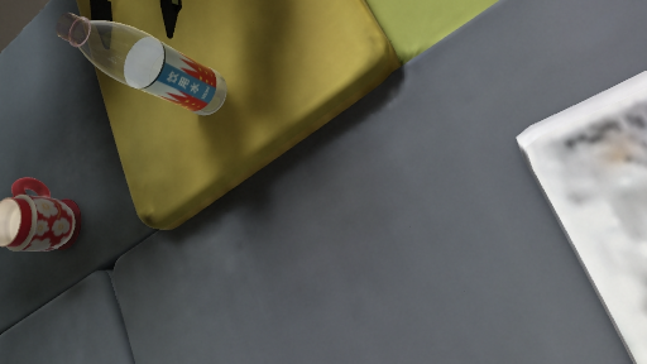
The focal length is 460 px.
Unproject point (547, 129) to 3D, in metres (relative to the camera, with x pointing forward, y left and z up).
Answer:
(0.479, -0.235, 0.055)

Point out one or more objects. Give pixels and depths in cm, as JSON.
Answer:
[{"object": "clear water bottle", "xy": [164, 65], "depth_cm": 53.5}]

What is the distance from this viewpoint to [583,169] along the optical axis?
457 mm

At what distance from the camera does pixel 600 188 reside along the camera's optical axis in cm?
44.9

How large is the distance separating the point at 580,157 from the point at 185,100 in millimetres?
463

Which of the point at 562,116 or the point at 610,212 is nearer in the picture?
the point at 610,212

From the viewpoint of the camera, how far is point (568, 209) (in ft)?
1.503

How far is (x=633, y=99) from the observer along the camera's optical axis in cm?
44.8

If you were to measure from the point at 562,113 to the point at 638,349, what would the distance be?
0.776ft

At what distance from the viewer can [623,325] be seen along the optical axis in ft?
1.391

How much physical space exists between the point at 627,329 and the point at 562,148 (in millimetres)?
179

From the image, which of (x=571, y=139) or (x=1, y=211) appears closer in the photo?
(x=571, y=139)

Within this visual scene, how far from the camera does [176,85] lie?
56.1 cm

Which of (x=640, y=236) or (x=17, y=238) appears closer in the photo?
(x=640, y=236)

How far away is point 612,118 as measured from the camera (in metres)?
0.454

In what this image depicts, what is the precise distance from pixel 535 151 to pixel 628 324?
0.183 metres

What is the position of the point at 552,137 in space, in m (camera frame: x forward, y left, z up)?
(0.473, -0.237, 0.046)

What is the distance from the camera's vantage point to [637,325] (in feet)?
1.376
